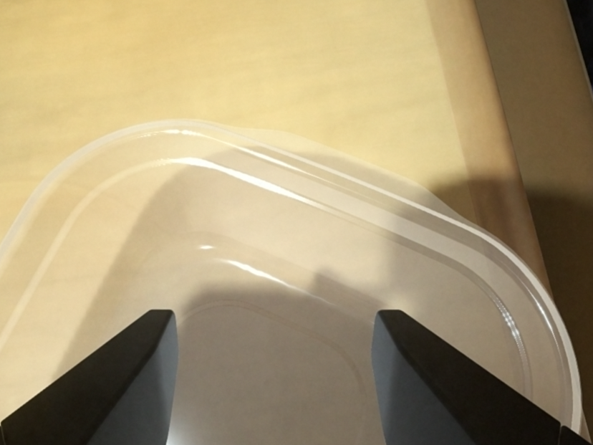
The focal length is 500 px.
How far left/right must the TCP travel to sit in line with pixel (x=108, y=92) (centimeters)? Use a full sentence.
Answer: The horizontal offset in the image from the tool tip to pixel (x=108, y=92) is 6.4 centimeters left.
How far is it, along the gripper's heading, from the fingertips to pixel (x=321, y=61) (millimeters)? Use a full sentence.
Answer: The gripper's remaining advance to be level with pixel (x=321, y=61) is 138 millimeters.
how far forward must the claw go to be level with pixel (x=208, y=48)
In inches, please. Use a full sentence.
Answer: Pixel (x=208, y=48) lies ahead of the gripper tips, along the gripper axis, by 5.7 inches.
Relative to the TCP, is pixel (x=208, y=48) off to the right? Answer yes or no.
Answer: No
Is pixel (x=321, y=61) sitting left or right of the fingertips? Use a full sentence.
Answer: To line up with pixel (x=321, y=61), the gripper must shift right.
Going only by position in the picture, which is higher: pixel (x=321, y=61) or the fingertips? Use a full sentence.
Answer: Pixel (x=321, y=61) is higher in the picture.
